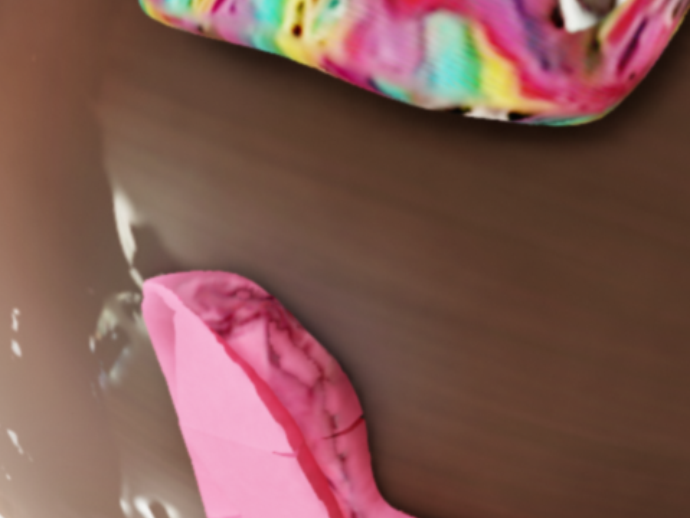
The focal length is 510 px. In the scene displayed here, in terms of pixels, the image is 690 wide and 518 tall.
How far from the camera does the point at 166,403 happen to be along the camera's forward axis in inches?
11.82

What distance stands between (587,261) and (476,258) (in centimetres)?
4.8

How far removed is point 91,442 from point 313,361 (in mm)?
228

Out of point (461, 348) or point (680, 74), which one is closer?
point (680, 74)

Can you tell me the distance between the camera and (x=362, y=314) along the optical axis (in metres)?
0.239

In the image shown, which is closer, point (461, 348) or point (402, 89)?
point (402, 89)

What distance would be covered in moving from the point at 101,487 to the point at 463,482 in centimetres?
28.7

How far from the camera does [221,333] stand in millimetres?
239

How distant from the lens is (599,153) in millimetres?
186

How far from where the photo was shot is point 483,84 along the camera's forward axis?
161 mm

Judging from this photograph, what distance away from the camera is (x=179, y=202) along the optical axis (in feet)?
0.846

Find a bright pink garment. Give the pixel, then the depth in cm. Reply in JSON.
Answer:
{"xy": [232, 410], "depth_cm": 23.6}

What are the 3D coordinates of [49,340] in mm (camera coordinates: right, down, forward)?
(-214, 64, 329)

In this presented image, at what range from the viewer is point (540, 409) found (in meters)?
0.224

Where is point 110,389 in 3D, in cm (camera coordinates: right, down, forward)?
(-15.9, 8.9, 31.7)

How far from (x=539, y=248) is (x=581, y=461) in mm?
115

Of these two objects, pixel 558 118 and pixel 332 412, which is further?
pixel 332 412

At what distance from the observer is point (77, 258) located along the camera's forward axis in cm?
29.7
